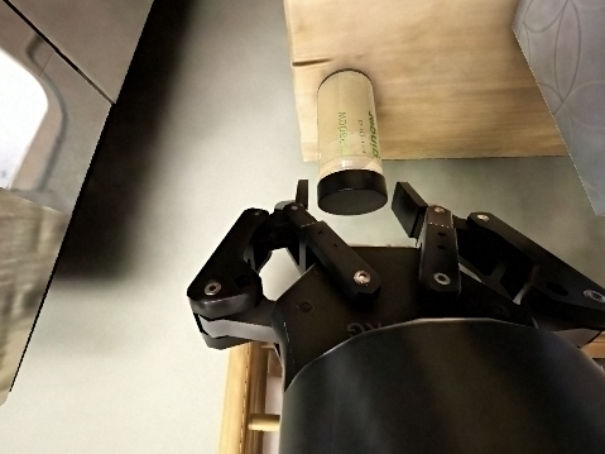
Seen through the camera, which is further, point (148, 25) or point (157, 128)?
point (148, 25)

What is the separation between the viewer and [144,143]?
33.7 cm

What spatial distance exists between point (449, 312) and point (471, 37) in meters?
0.189

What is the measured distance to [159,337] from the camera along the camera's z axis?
10.20 inches

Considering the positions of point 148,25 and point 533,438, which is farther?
point 148,25

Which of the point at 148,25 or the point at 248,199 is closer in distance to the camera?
the point at 248,199

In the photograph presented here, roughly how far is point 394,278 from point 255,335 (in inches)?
2.06

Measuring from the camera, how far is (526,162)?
289mm

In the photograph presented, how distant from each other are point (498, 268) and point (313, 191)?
0.213m

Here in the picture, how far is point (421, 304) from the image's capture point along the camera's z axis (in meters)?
0.078

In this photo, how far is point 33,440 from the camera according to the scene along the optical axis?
240 mm

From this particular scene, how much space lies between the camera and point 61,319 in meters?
0.271

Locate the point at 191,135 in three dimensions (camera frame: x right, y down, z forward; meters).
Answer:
(-0.163, -0.136, 0.336)

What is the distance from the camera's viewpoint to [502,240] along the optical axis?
0.104 meters

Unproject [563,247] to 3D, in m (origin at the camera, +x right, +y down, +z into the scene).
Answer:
(0.282, 0.019, 0.258)

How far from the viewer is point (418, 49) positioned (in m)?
0.162

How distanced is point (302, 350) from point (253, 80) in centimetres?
40.8

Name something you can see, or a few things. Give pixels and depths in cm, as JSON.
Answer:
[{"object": "ginger jar", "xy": [354, 133], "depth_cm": 15.6}]
